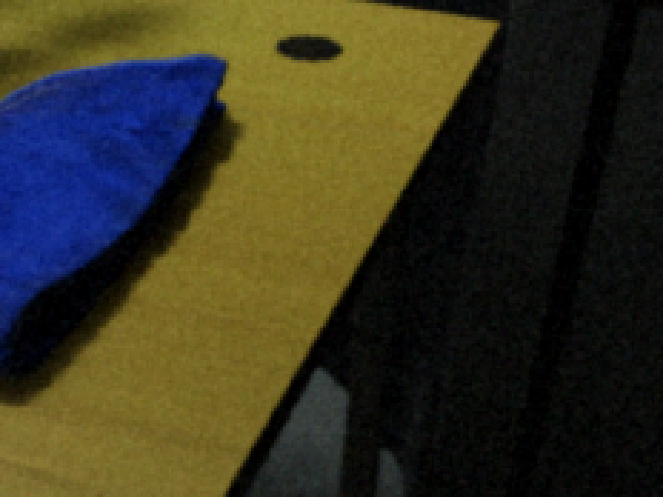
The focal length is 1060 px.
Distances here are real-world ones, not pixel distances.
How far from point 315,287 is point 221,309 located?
0.06 metres

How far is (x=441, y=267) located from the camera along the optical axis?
128.3cm

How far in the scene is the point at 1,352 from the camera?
19.98 inches

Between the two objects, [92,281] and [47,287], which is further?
[92,281]

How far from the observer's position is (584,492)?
1545mm

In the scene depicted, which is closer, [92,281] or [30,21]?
[92,281]

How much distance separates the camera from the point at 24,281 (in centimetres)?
53.8

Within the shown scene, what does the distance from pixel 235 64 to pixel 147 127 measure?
0.21 metres

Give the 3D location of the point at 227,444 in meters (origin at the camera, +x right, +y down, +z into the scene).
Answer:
(-0.050, 0.093, 0.498)

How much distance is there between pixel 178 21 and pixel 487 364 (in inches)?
39.01

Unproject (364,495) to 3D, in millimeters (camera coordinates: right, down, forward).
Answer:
(39, 300, 1280)

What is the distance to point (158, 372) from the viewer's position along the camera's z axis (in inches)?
21.27

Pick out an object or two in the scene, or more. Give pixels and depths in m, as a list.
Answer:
- blue folded towel (1, 258): 0.568 m

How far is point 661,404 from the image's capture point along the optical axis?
5.685 feet

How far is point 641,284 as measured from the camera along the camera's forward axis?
203.9 centimetres

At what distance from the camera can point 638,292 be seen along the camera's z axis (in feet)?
6.60

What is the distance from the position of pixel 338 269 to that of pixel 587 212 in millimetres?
507
